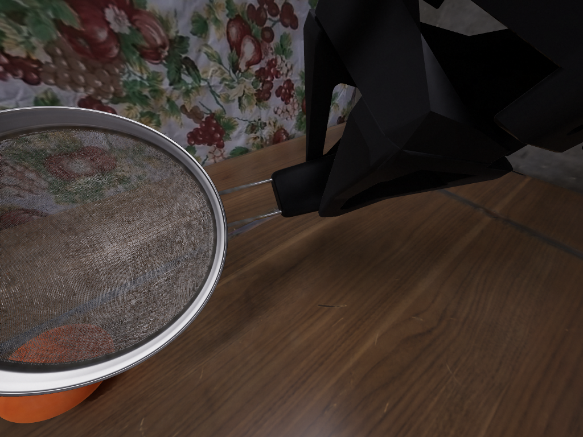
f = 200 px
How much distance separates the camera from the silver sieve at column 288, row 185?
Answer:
12.0 centimeters
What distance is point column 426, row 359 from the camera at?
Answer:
22.1 centimeters
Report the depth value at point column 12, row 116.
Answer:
9.6 centimeters
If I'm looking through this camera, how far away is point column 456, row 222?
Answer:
36.9 centimeters
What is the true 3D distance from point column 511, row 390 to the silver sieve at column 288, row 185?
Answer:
31.2 centimeters
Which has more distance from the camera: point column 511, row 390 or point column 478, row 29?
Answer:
point column 478, row 29
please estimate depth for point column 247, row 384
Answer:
20.8 centimeters
